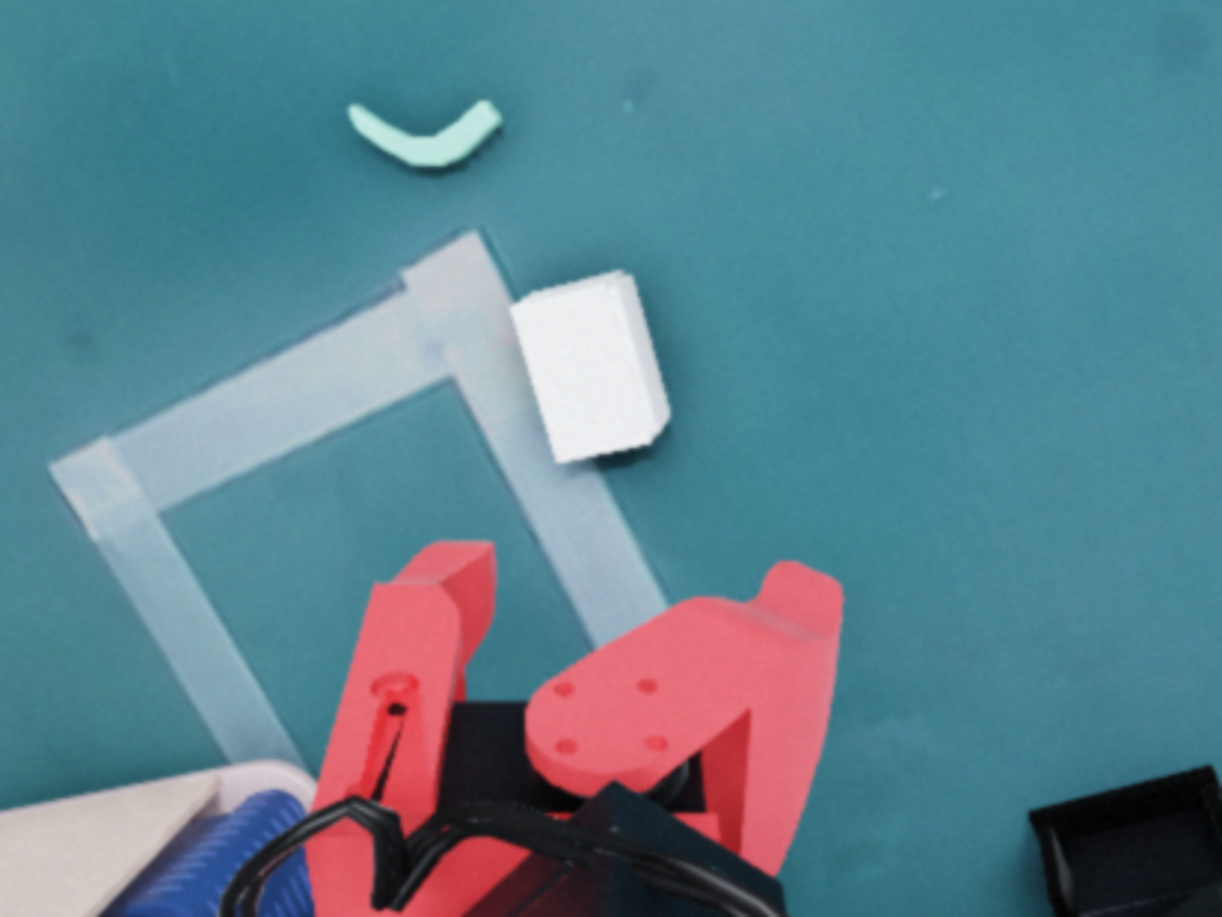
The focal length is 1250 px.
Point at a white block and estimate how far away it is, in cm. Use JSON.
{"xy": [591, 384], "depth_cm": 23.6}
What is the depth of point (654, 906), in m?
0.096
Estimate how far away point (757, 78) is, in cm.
22.8
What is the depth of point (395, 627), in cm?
14.0
